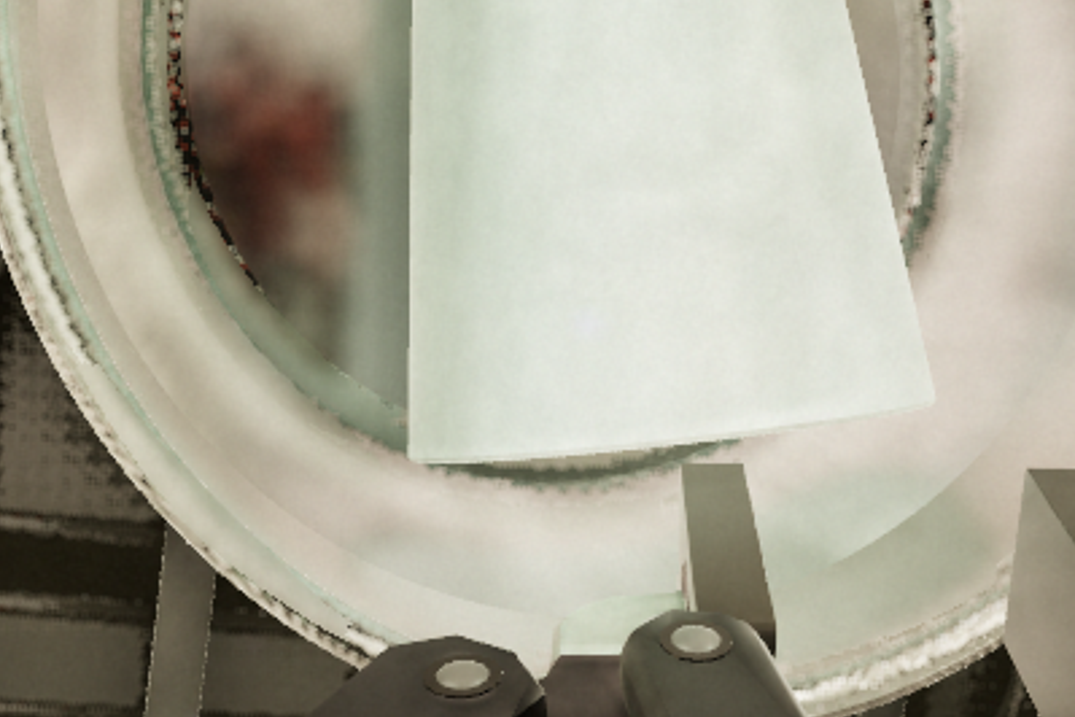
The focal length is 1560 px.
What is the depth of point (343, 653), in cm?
20.6
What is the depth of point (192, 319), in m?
0.27
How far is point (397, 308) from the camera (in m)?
0.29
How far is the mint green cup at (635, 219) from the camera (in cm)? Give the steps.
Physical size ≈ 7.6 cm
Edge pixels: (410, 219), (894, 219)
Apparent size = 894 − 410 = 484 px
Depth = focal length × physical size ÷ apparent size = 1560 × 7.6 ÷ 484 = 24.5 cm
